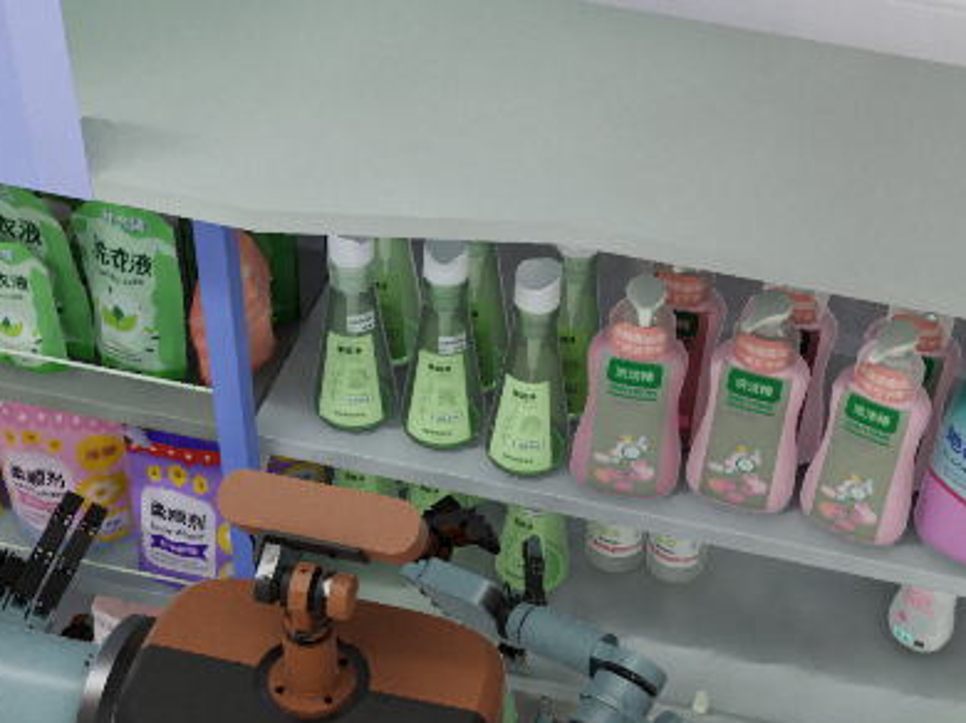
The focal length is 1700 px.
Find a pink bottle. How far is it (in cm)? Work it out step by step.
Pixel: (617, 444)
Endpoints: (589, 377), (680, 392)
Size in pixels = sqrt((680 - 589)^2 + (392 - 377)^2) = 92 px
True size: about 8.6 cm
Distance from the camera = focal length * true size / size in pixels = 1700 * 8.6 / 92 = 158.9 cm
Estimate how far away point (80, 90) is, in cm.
150.2
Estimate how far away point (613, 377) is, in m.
1.577
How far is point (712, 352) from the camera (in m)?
1.662
